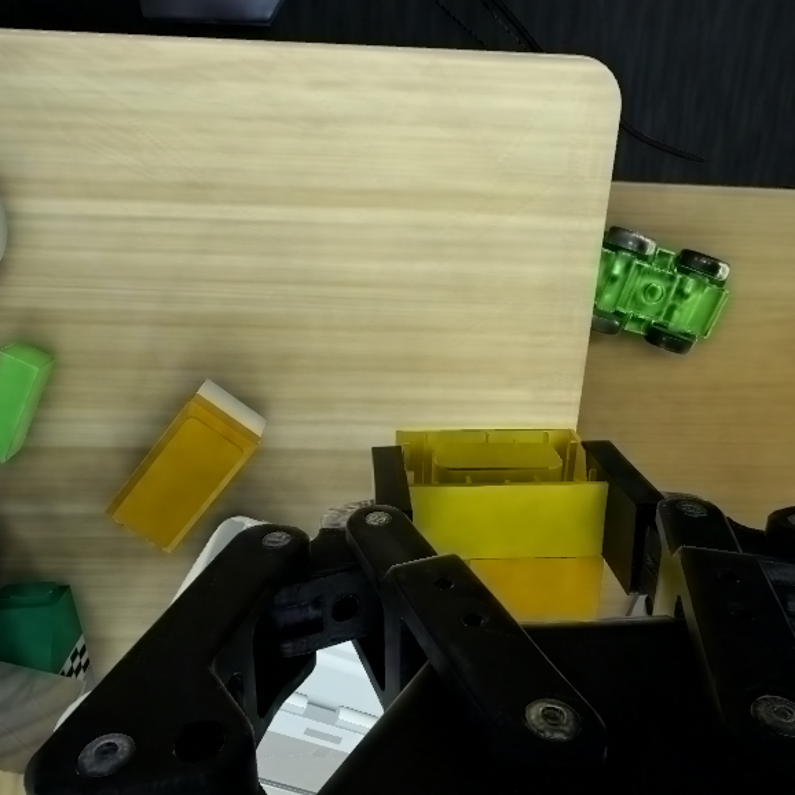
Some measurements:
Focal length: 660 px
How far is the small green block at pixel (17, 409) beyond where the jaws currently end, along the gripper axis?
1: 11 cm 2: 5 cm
1
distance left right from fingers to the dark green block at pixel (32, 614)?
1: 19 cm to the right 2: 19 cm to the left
2
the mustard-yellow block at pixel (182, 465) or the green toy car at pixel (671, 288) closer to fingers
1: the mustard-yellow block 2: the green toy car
1
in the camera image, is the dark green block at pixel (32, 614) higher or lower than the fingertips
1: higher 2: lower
2
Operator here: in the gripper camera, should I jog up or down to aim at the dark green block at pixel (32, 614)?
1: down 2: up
1
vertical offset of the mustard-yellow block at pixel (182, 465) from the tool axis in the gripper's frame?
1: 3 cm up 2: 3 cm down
2
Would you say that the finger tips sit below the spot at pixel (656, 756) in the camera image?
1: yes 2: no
2
